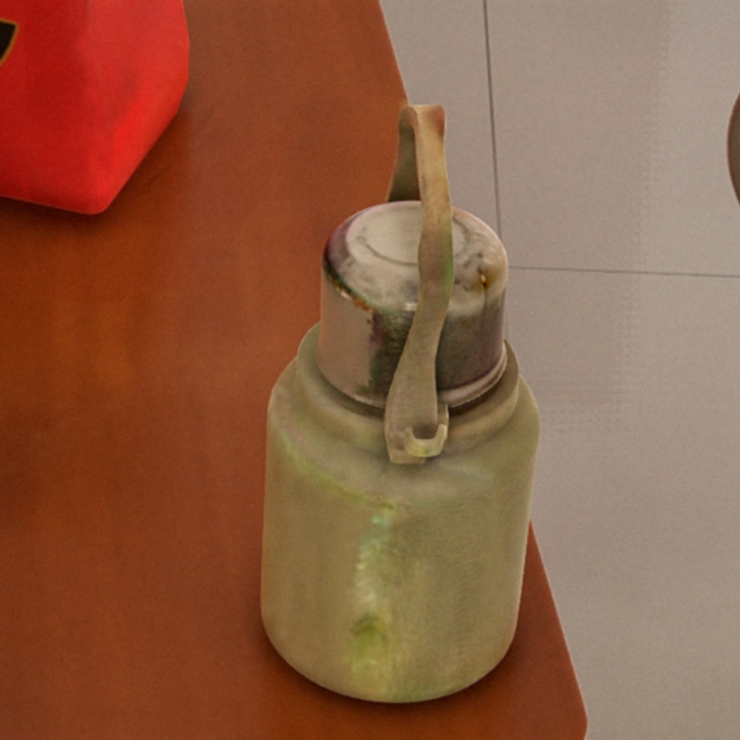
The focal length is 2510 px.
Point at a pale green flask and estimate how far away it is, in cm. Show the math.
Location: (404, 572)
Endpoints: (269, 398), (537, 408)
Apparent span = sqrt((537 - 269)^2 + (408 - 398)^2) = 268 px
Real span: about 10.2 cm
Depth = focal length * real span / apparent span = 2510 * 10.2 / 268 = 95.5 cm
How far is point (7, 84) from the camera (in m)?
1.201
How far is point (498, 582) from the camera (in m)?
0.965
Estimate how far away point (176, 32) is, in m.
1.288
